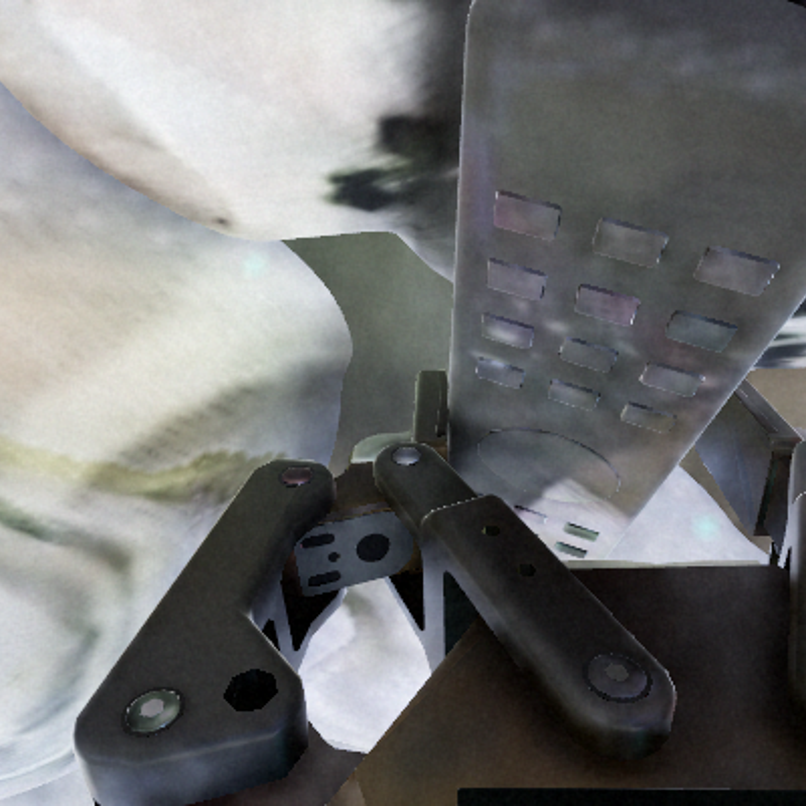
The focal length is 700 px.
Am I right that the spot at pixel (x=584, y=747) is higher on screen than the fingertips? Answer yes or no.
No
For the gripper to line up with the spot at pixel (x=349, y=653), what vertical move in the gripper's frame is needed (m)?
0.108 m down
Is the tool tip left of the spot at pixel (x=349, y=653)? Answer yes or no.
No
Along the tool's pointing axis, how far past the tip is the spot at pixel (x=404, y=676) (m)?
0.021 m
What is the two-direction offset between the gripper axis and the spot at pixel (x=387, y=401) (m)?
0.050 m left, 0.032 m down
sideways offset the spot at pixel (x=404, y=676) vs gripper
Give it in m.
0.044 m left
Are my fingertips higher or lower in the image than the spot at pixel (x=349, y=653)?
Higher
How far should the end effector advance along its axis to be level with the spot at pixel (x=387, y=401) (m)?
0.060 m
